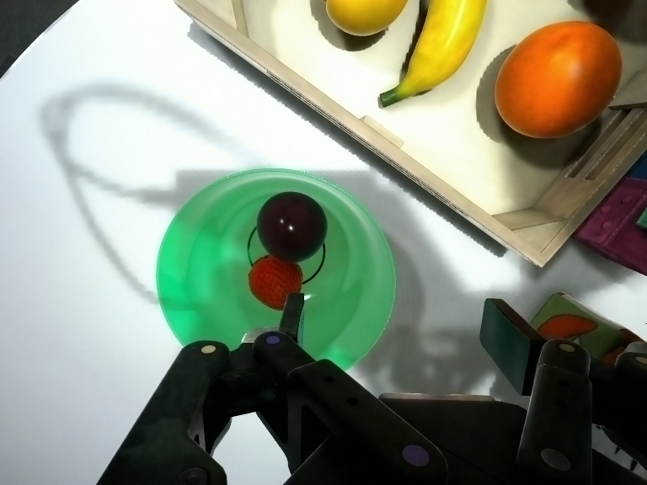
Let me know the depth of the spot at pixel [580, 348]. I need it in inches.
Roughly 4.5 in.
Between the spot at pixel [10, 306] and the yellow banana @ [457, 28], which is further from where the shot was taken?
Probably the spot at pixel [10, 306].
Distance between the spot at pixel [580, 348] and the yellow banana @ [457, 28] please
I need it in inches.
That's roughly 8.1 in.
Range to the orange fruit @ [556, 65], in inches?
Its depth is about 8.5 in.
